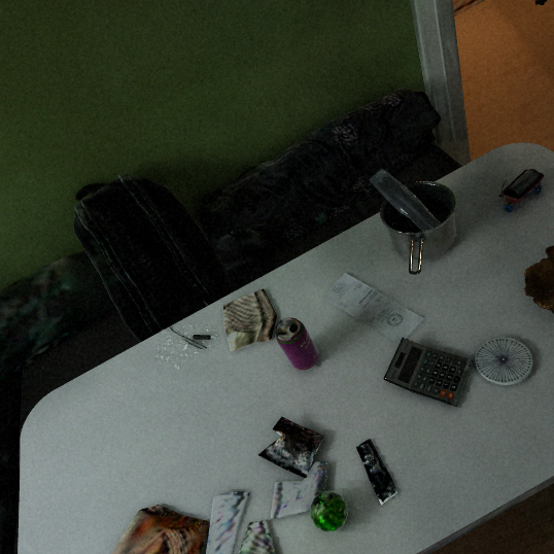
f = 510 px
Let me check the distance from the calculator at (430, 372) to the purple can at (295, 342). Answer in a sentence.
The Euclidean distance from the calculator at (430, 372) to the purple can at (295, 342) measures 275 millimetres.
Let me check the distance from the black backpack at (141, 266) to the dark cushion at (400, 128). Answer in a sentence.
The Euclidean distance from the black backpack at (141, 266) to the dark cushion at (400, 128) measures 931 millimetres.
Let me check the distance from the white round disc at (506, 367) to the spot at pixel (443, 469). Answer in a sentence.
The Euclidean distance from the white round disc at (506, 367) to the spot at pixel (443, 469) measures 229 millimetres.
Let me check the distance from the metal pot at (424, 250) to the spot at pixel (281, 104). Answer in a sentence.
The Euclidean distance from the metal pot at (424, 250) to the spot at pixel (281, 104) measures 813 millimetres.
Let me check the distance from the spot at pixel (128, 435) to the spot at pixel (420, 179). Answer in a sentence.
The Euclidean distance from the spot at pixel (128, 435) to the spot at pixel (420, 179) measures 1192 millimetres.
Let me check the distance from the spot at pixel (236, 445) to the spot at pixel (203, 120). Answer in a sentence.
The Euclidean distance from the spot at pixel (236, 445) to the spot at pixel (203, 120) measures 1057 millimetres.
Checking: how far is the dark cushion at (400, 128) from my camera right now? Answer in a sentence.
From where the picture was taken, the dark cushion at (400, 128) is about 1668 millimetres away.
